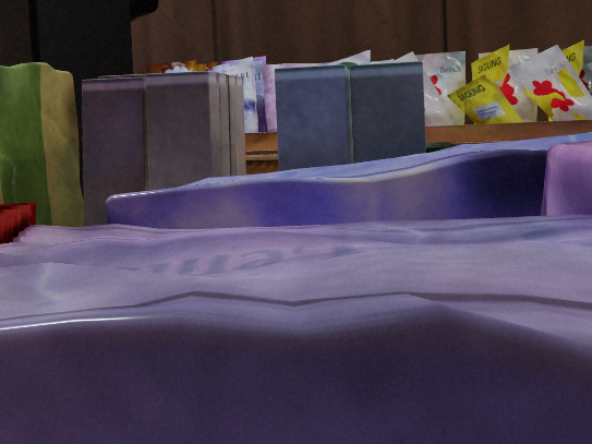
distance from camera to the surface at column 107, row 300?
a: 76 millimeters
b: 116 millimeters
b: 116 millimeters
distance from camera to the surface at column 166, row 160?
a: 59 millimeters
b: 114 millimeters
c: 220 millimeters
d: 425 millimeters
d: 425 millimeters
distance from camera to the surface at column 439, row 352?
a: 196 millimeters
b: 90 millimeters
b: 90 millimeters
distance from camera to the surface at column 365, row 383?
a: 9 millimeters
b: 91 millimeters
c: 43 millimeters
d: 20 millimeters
b: 91 millimeters
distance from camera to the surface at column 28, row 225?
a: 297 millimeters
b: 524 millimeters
a: 297 millimeters
